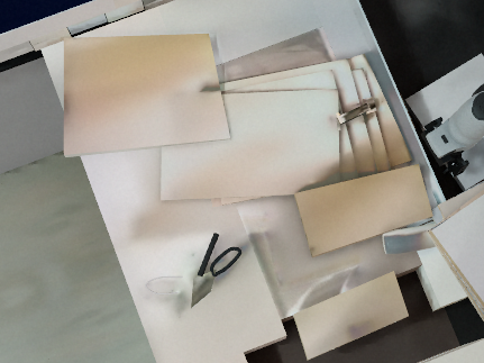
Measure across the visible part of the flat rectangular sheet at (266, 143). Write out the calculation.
Actual size ≈ 43.5 cm
Endpoints: (161, 148), (339, 140)
Size in the image = √((339 − 161)² + (148 − 140)²) = 178 px
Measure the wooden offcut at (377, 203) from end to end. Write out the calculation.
Actual size ≈ 30.9 cm
Endpoints: (303, 225), (425, 190)
Size in the image = √((425 − 303)² + (225 − 190)²) = 127 px
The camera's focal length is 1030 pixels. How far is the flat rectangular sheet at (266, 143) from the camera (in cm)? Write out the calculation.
Distance = focal length × actual size / size in the image = 1030 × 43.5 / 178 = 251.7 cm
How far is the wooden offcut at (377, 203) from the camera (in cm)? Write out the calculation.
Distance = focal length × actual size / size in the image = 1030 × 30.9 / 127 = 250.6 cm
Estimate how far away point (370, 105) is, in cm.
254.5
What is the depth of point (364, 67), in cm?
258.0
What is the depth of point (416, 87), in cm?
269.2
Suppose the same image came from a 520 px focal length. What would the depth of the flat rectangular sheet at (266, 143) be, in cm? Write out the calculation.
Distance = focal length × actual size / size in the image = 520 × 43.5 / 178 = 127.1 cm
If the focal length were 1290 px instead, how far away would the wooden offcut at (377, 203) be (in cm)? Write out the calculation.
Distance = focal length × actual size / size in the image = 1290 × 30.9 / 127 = 313.9 cm
